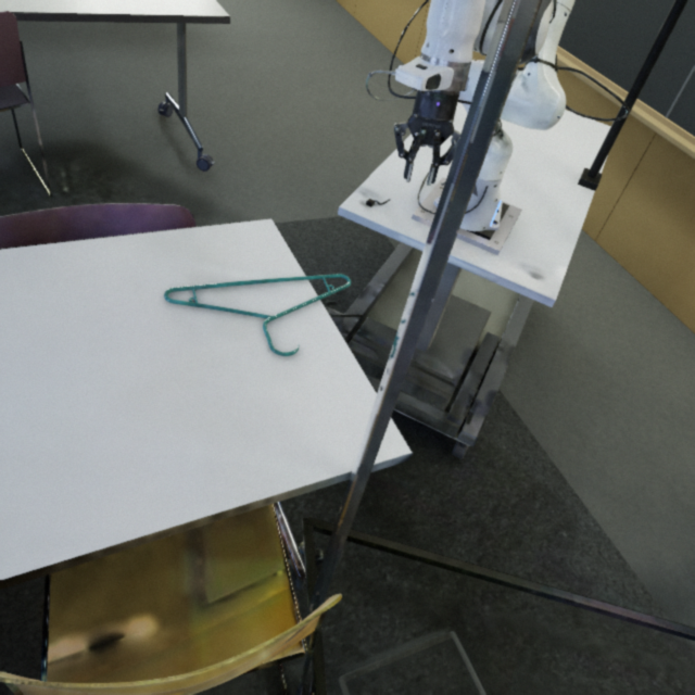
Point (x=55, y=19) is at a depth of 2.23 m.
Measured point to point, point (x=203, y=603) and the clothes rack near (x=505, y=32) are 1.09 m apart.
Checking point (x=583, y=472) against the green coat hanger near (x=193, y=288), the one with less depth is the green coat hanger near (x=193, y=288).
